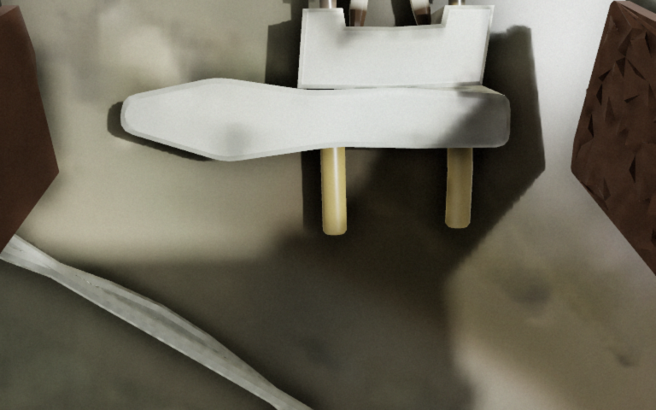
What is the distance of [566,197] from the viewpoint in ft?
0.351

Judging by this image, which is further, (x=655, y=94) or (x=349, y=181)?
(x=349, y=181)

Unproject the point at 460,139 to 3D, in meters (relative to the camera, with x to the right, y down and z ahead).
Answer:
(0.020, -0.010, 0.091)

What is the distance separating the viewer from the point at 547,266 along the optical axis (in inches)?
4.31

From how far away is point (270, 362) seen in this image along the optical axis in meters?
0.111

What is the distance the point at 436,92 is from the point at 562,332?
0.053 meters

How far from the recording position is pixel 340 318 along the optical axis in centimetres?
11.0

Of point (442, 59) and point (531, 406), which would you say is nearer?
point (442, 59)

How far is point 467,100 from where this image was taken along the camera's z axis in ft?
0.294

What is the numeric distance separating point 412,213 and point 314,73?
3.2cm

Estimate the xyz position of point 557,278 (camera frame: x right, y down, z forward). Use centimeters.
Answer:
(4.1, 1.3, 11.0)

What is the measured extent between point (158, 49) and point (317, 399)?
0.068 m

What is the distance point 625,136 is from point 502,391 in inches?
2.25

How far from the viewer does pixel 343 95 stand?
3.50 inches

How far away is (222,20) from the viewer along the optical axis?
9.9 centimetres

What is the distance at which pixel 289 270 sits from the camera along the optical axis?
107mm
